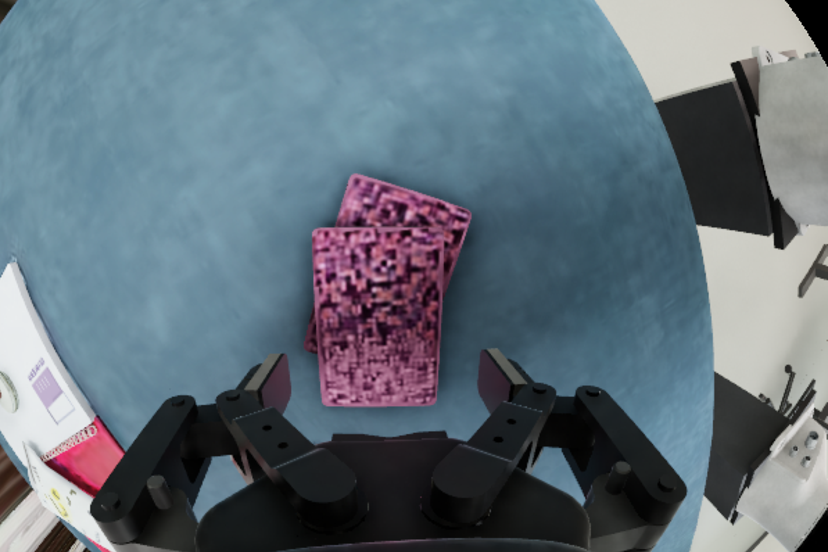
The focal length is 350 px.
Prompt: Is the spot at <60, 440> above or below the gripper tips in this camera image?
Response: below

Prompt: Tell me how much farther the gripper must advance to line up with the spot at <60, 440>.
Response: 0.02m

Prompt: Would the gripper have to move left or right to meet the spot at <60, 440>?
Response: left

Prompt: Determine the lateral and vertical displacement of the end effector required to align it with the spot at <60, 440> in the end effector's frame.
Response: 0.28m left and 0.10m down

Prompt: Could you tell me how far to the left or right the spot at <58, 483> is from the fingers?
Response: 0.31m left

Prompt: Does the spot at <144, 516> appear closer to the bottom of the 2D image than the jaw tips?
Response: yes

